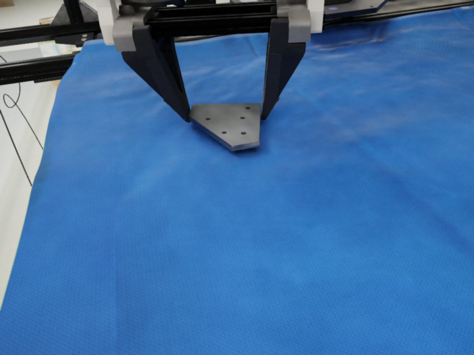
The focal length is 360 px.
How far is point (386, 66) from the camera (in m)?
0.398
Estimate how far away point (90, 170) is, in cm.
26.9
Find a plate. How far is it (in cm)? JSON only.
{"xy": [238, 127], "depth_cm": 28.3}
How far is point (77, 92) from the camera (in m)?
0.381
